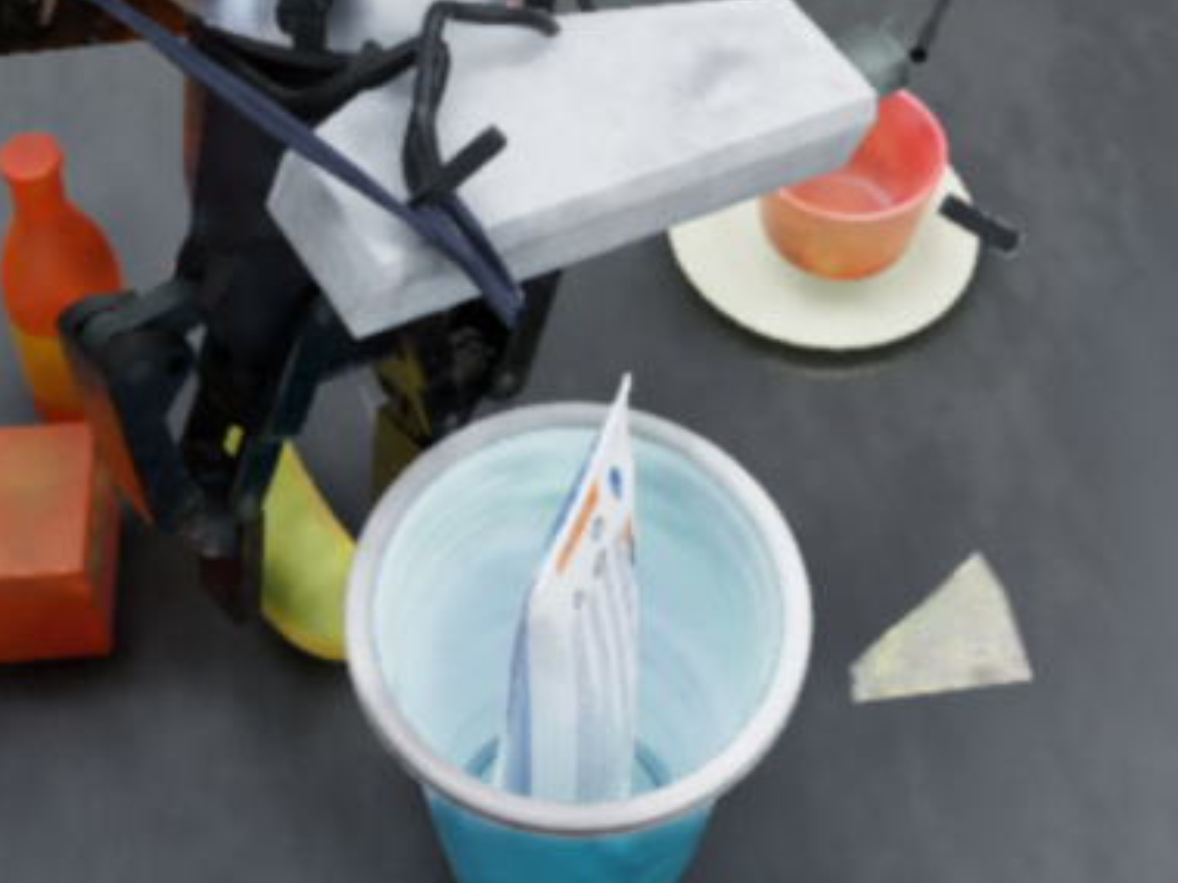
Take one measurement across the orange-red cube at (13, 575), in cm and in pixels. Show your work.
Real size ≈ 6.2 cm
Edge pixels: (4, 429), (19, 658)
Size in pixels = √((19 − 4)² + (658 − 429)²) = 229 px
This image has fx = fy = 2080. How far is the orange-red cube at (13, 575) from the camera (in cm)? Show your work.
Distance = focal length × real size ÷ size in pixels = 2080 × 6.2 ÷ 229 = 56.3 cm
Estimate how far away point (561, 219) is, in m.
0.408
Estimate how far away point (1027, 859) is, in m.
0.529
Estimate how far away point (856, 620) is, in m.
0.573
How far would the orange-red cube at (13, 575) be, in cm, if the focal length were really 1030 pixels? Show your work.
Distance = focal length × real size ÷ size in pixels = 1030 × 6.2 ÷ 229 = 27.9 cm
